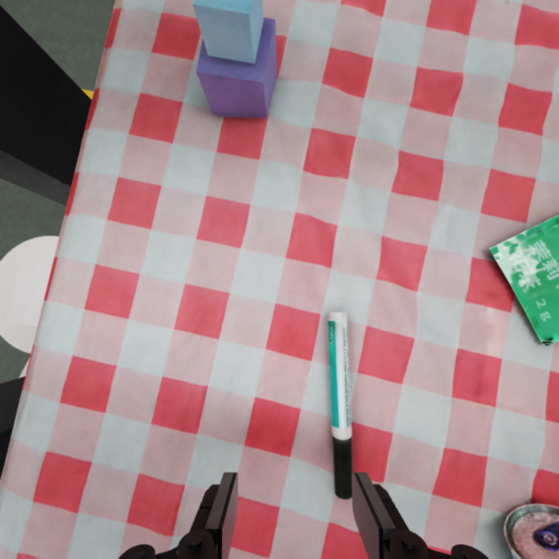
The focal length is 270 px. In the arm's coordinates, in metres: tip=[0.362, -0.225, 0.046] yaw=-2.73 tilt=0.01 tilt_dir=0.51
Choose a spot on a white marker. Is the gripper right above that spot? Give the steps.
White marker: pixel (343, 389)
Where the gripper would land: (290, 414)
Error right in the picture: about 0.042 m
Error up in the picture: about 0.026 m
Picture right, in the arm's axes = (cos(yaw), sin(yaw)) = (cos(-2.73), sin(-2.73)) = (-0.916, -0.400)
Picture up, in the arm's axes = (-sin(yaw), cos(yaw)) = (0.400, -0.916)
Move = error right * picture right + error up * picture up = 0.042 * (-0.916, -0.400) + 0.026 * (0.400, -0.916) = (-0.028, -0.041) m
Goal = tip + move = (0.362, -0.225) + (-0.028, -0.041) = (0.334, -0.266) m
Distance to move = sqrt((-0.028)^2 + (-0.041)^2) = 0.050 m
Lined up (within 0.02 m)? 0.050 >= 0.02, so no
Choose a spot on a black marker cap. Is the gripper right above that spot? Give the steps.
Black marker cap: pixel (340, 454)
Where the gripper would land: (290, 414)
Error right in the picture: about 0.039 m
Error up in the picture: about -0.024 m
Picture right, in the arm's axes = (cos(yaw), sin(yaw)) = (cos(-2.73), sin(-2.73)) = (-0.916, -0.400)
Picture up, in the arm's axes = (-sin(yaw), cos(yaw)) = (0.400, -0.916)
Move = error right * picture right + error up * picture up = 0.039 * (-0.916, -0.400) + (-0.024) * (0.400, -0.916) = (-0.045, 0.006) m
Goal = tip + move = (0.362, -0.225) + (-0.045, 0.006) = (0.317, -0.219) m
Distance to move = sqrt((-0.045)^2 + 0.006^2) = 0.045 m
Lined up (within 0.02 m)? 0.045 >= 0.02, so no
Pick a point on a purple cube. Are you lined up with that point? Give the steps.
Purple cube: pixel (258, 79)
Where the gripper would land: (290, 414)
Error right in the picture: about -0.026 m
Error up in the picture: about 0.258 m
Picture right, in the arm's axes = (cos(yaw), sin(yaw)) = (cos(-2.73), sin(-2.73)) = (-0.916, -0.400)
Picture up, in the arm's axes = (-sin(yaw), cos(yaw)) = (0.400, -0.916)
Move = error right * picture right + error up * picture up = -0.026 * (-0.916, -0.400) + 0.258 * (0.400, -0.916) = (0.127, -0.226) m
Goal = tip + move = (0.362, -0.225) + (0.127, -0.226) = (0.489, -0.451) m
Distance to move = sqrt(0.127^2 + (-0.226)^2) = 0.259 m
Lined up (within 0.02 m)? 0.259 >= 0.02, so no
